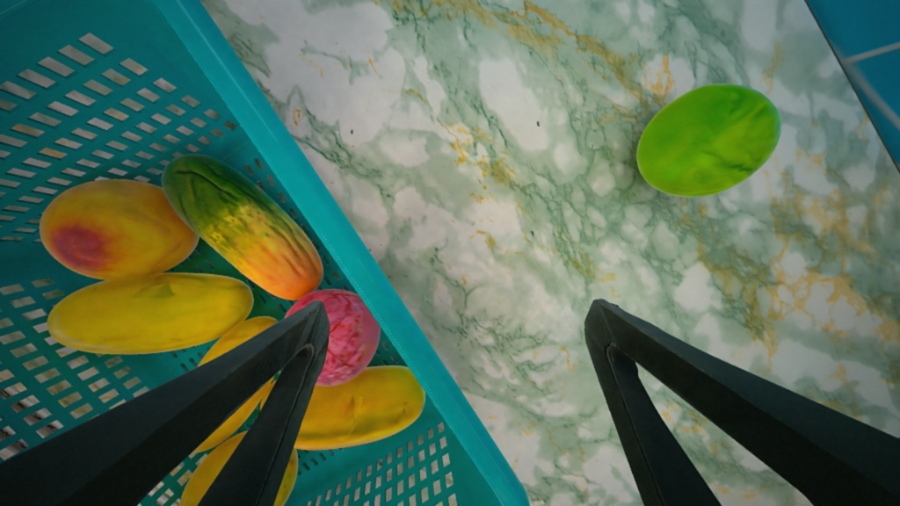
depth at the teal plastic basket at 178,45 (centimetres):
13.1
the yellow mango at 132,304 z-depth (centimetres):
16.8
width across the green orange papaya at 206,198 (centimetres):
4.9
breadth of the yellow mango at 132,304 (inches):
2.1
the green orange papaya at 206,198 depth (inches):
6.4
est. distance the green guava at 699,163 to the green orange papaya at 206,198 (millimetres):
315
